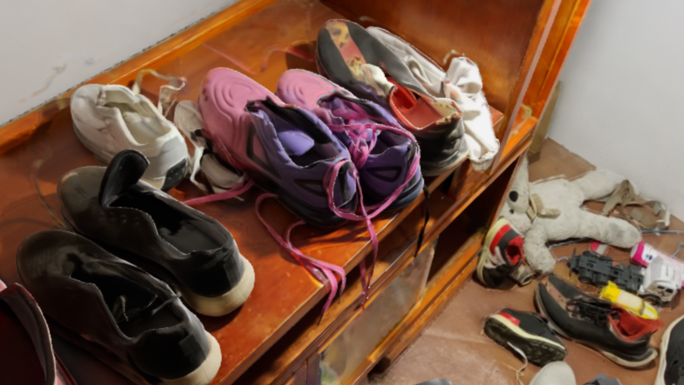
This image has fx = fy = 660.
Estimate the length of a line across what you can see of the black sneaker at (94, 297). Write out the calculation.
Real size ≈ 27.6 cm
Edges: (17, 248), (215, 375)
Size in pixels = sqrt((215 - 17)^2 + (375 - 248)^2) = 235 px
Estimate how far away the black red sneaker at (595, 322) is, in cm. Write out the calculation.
Real size ≈ 31.9 cm
Edges: (534, 290), (654, 354)
Size in pixels = sqrt((654 - 534)^2 + (354 - 290)^2) = 136 px
Distance from the camera = focal length * real size / size in pixels = 660 * 31.9 / 136 = 154.8 cm
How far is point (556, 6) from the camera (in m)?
0.944
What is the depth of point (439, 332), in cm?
159.1
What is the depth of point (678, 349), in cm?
161.0
